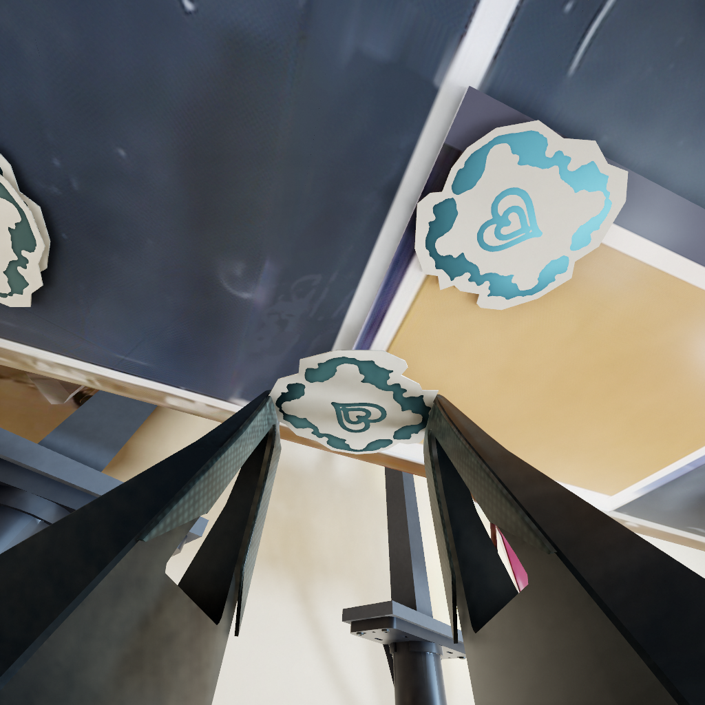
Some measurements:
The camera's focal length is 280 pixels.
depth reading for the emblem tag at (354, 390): 8.9 cm
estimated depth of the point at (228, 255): 10.3 cm
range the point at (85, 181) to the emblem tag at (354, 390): 11.2 cm
